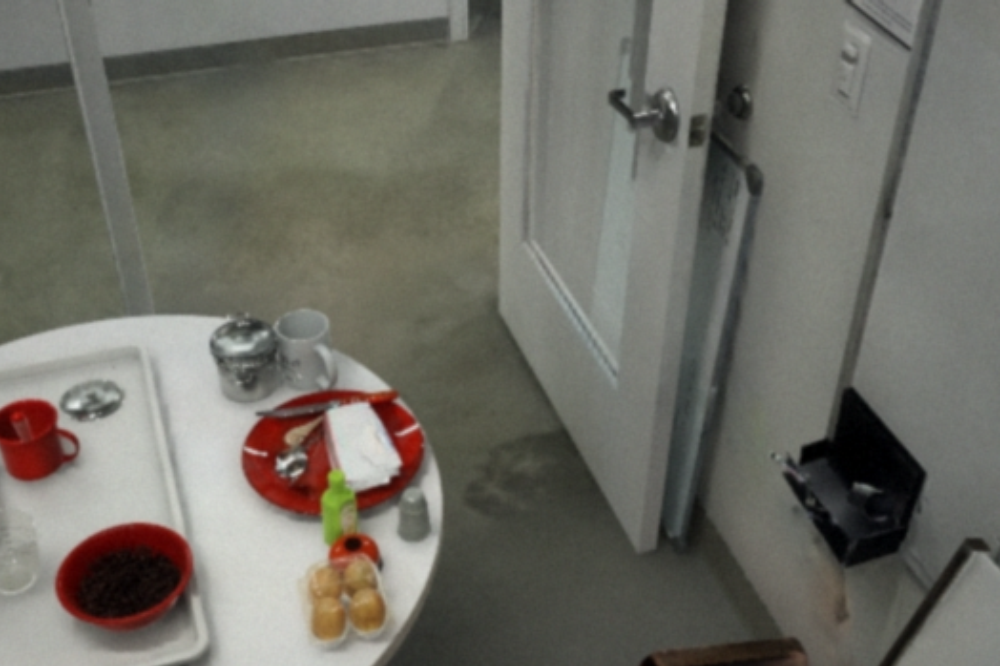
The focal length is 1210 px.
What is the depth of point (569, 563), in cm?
256.0
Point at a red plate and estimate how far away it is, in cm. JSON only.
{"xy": [254, 453], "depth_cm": 171.9}
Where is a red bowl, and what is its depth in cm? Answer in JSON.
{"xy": [79, 558], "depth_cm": 151.7}
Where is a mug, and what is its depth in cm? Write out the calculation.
Pixel: (292, 344)
Edge pixels: (301, 309), (311, 390)
Span in pixels = √((311 − 301)² + (390 − 309)²) = 82 px
Actual span ≈ 12.6 cm
Depth = focal length × actual span ÷ span in pixels = 1210 × 12.6 ÷ 82 = 185.9 cm
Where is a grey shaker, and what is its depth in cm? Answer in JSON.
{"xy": [416, 504], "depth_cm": 157.8}
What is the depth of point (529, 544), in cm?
260.3
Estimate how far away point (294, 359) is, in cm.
182.2
